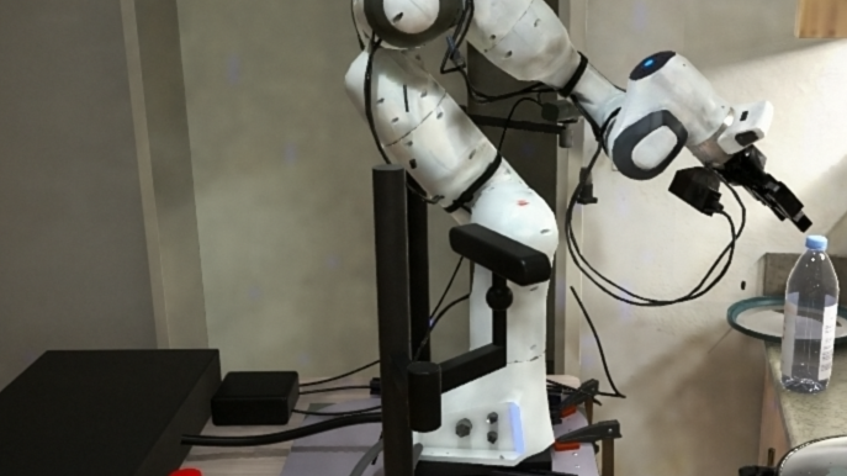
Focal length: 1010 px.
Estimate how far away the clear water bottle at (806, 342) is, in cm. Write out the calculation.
Real span ≈ 23.6 cm
Endpoints: (802, 394), (816, 249)
Span in the image = √((816 - 802)² + (394 - 249)²) = 146 px
Depth = focal length × real span / span in the image = 1010 × 23.6 / 146 = 163.3 cm
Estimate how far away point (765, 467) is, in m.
1.254
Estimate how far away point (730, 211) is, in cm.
205.9
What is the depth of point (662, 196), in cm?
206.2
